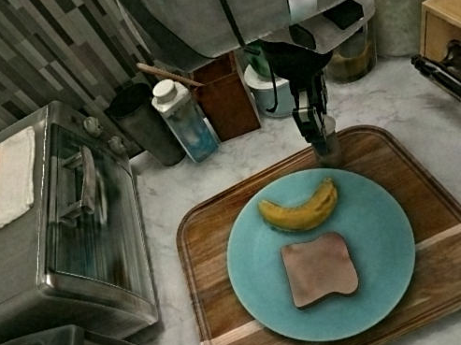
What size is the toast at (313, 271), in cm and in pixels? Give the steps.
Real span ≈ 8.7 cm
Opposite edges: (288, 278), (352, 261)
Apparent span = √((352 − 288)² + (278 − 261)²) = 66 px
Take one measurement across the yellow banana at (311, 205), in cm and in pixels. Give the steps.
Real span ≈ 10.7 cm
Opposite edges: (266, 221), (336, 197)
Apparent span = √((336 − 266)² + (221 − 197)²) = 74 px
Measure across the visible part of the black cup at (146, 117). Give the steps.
Real span ≈ 17.6 cm
Opposite edges: (120, 91), (185, 156)
Apparent span = √((185 − 120)² + (156 − 91)²) = 92 px
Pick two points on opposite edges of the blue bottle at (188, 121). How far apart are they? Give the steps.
Real span ≈ 6.3 cm
Opposite edges: (173, 133), (200, 113)
Apparent span = √((200 − 173)² + (133 − 113)²) = 34 px
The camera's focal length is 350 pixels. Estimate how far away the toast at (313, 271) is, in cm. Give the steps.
Distance from the camera = focal length × real span ÷ apparent span = 350 × 8.7 ÷ 66 = 46.1 cm
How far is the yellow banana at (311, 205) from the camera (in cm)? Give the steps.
Distance from the camera = focal length × real span ÷ apparent span = 350 × 10.7 ÷ 74 = 50.6 cm
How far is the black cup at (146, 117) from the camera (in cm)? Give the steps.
Distance from the camera = focal length × real span ÷ apparent span = 350 × 17.6 ÷ 92 = 67.0 cm
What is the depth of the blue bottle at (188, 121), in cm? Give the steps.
Distance from the camera = focal length × real span ÷ apparent span = 350 × 6.3 ÷ 34 = 64.9 cm
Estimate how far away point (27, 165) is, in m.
0.517
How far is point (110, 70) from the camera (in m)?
0.654
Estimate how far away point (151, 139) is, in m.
0.662
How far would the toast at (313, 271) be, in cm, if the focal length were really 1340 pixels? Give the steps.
Distance from the camera = focal length × real span ÷ apparent span = 1340 × 8.7 ÷ 66 = 176.6 cm
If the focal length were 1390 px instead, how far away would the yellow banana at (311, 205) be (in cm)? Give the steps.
Distance from the camera = focal length × real span ÷ apparent span = 1390 × 10.7 ÷ 74 = 201.0 cm
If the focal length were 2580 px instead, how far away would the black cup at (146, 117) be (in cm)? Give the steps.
Distance from the camera = focal length × real span ÷ apparent span = 2580 × 17.6 ÷ 92 = 493.6 cm
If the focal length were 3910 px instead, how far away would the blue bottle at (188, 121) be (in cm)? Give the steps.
Distance from the camera = focal length × real span ÷ apparent span = 3910 × 6.3 ÷ 34 = 724.5 cm
